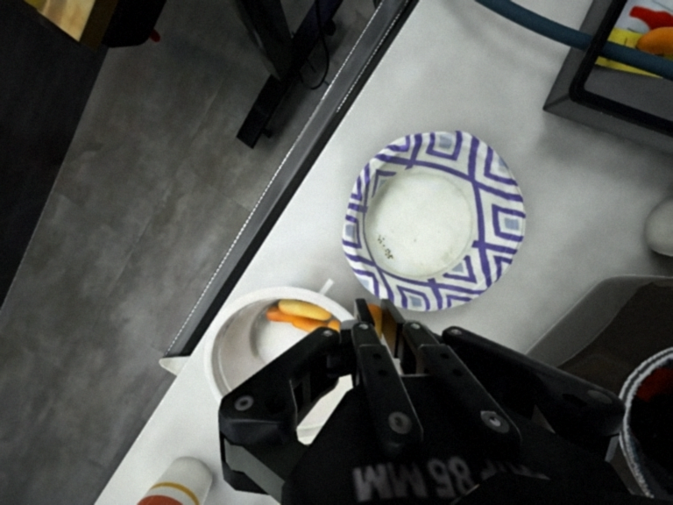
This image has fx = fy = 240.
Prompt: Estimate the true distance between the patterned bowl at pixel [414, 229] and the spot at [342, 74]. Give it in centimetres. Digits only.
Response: 18.9

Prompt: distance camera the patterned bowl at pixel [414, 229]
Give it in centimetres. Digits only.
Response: 23.4

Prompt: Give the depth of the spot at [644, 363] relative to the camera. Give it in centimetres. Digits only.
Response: 14.3

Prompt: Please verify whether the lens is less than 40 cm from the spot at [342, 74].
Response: Yes.

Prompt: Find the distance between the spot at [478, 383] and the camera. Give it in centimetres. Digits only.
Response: 7.6

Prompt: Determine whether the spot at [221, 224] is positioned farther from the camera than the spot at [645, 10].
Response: Yes.

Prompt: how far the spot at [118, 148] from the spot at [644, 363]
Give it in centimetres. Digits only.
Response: 159.4

